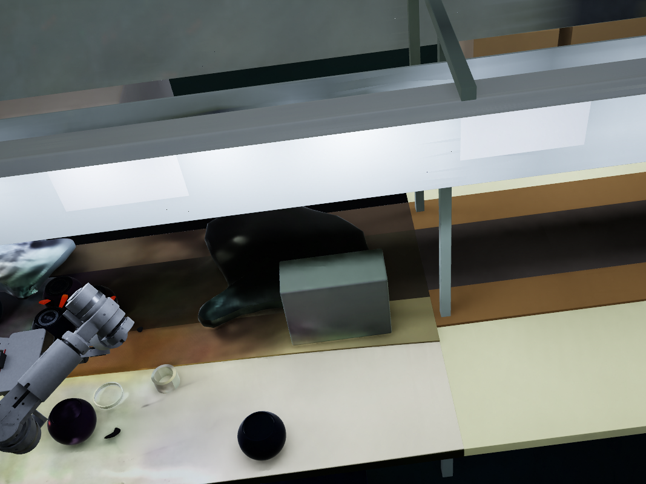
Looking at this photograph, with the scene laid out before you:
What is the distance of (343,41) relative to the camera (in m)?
2.241

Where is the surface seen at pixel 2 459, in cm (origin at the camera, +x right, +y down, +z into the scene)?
(-91.0, 61.9, 207.9)

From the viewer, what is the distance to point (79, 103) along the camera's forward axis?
3.382 m

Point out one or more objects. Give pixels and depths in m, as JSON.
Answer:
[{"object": "black sphere", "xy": [269, 429], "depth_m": 1.941}, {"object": "grey case", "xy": [347, 313], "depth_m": 2.137}, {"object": "dark purple speaker", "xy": [76, 421], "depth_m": 2.029}]

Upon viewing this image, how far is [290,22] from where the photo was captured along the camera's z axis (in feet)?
7.181

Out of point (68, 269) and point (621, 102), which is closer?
point (621, 102)

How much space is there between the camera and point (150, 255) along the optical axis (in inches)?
102.58

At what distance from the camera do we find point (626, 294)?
2218 mm

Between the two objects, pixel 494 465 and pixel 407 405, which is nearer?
pixel 407 405

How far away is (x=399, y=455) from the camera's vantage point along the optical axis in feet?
6.345

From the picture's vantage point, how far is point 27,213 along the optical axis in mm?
1742

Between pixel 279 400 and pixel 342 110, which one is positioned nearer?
pixel 342 110

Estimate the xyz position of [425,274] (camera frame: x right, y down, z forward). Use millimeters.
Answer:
(341, 107, 2380)

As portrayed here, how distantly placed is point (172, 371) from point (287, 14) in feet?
3.704

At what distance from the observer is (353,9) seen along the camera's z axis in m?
2.172

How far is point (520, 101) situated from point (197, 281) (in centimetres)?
140.3

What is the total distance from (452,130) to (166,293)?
123.3cm

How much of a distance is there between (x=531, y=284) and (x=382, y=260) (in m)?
0.537
